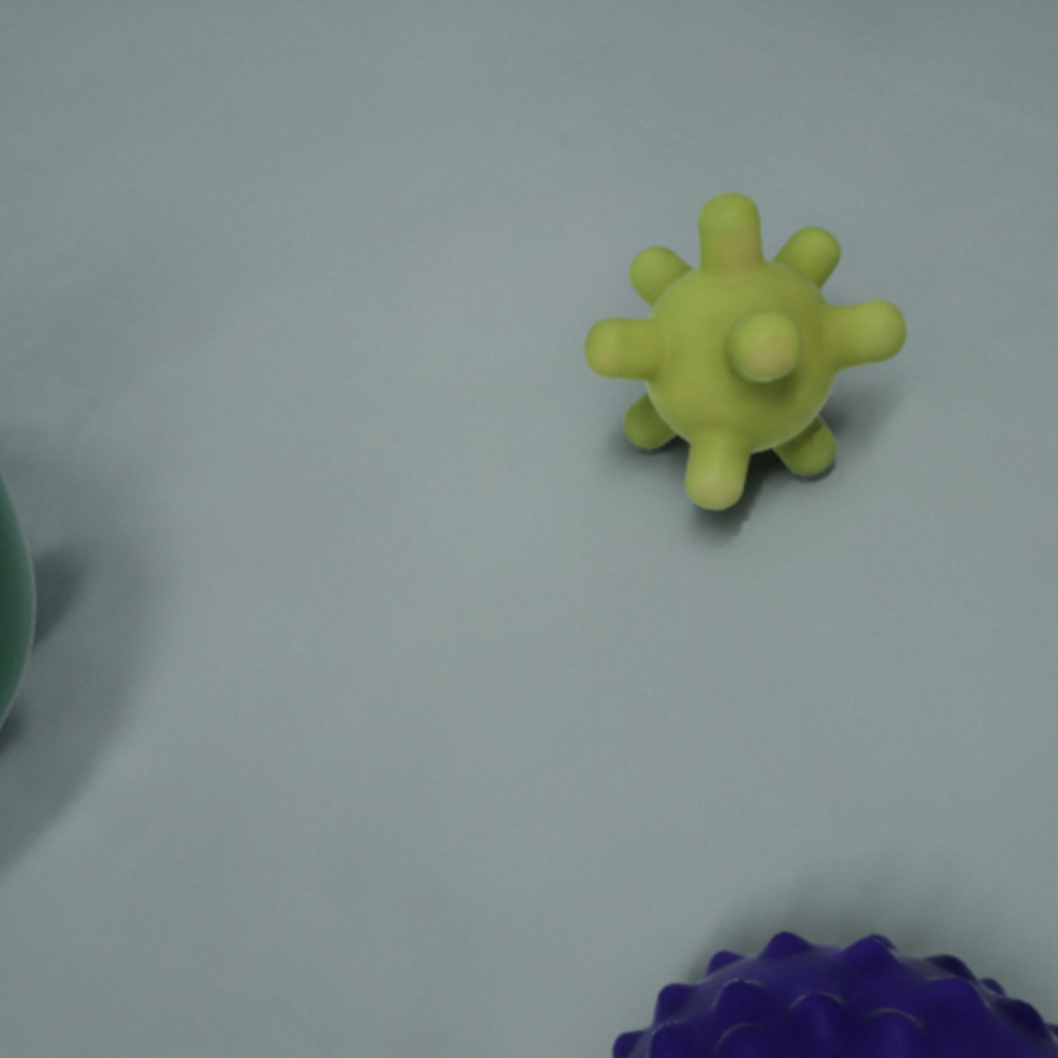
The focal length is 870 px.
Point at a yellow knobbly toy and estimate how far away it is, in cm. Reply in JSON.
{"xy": [755, 371], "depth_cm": 18.5}
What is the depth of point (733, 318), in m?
0.20
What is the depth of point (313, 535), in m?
0.24
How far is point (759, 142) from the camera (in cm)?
31.8
